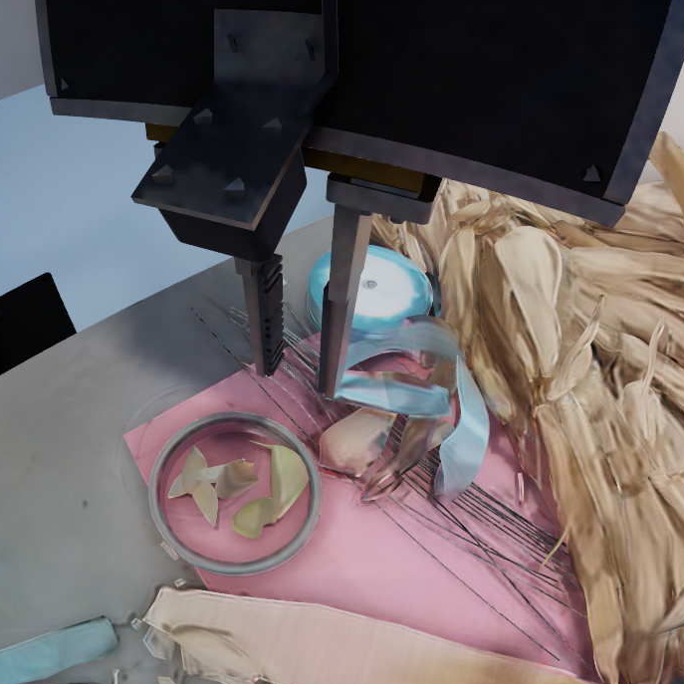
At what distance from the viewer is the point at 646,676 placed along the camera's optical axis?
0.157 m

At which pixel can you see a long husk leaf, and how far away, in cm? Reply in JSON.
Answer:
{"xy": [387, 657], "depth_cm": 18.2}

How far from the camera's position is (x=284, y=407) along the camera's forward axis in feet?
0.895

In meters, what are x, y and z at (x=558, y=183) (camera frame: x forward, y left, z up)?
(0.084, -0.044, 0.032)

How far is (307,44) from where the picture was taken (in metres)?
0.077

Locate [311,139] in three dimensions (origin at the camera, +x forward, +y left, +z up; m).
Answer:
(0.096, 0.007, 0.044)

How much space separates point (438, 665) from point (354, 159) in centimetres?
21.3

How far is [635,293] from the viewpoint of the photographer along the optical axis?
239mm

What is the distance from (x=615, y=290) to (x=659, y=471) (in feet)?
0.367

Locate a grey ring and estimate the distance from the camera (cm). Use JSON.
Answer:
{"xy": [158, 510], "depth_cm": 21.1}

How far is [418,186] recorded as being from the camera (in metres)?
0.100

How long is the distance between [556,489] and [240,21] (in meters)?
0.240

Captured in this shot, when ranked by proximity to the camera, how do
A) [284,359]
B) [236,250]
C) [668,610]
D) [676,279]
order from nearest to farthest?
[236,250] < [668,610] < [676,279] < [284,359]

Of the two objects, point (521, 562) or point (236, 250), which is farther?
point (521, 562)

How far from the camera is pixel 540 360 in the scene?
233mm

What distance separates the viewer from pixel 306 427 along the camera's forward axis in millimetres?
266

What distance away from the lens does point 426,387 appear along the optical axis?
0.772 ft

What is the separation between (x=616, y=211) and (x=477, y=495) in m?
0.205

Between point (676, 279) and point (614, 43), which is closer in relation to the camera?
point (614, 43)
